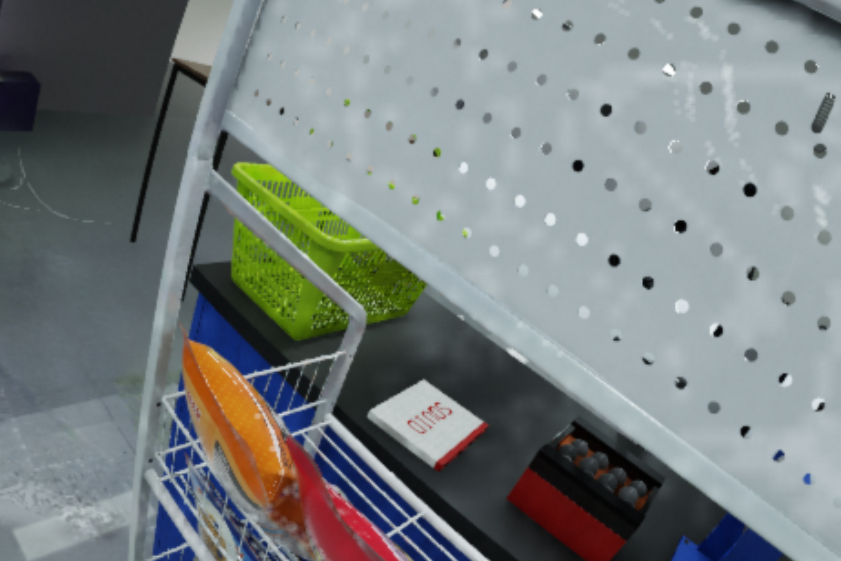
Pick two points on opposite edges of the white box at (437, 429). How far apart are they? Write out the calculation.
Actual size ≈ 11.8 cm
Edges: (395, 396), (464, 449)
Apparent size = √((464 − 395)² + (449 − 396)²) = 87 px
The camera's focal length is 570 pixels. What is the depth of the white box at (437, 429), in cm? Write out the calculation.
Depth = focal length × actual size / apparent size = 570 × 11.8 / 87 = 77.3 cm
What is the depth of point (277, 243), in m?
0.46
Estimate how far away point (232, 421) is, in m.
0.38
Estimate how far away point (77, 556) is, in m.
1.14
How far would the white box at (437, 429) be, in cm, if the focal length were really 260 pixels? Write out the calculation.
Depth = focal length × actual size / apparent size = 260 × 11.8 / 87 = 35.3 cm
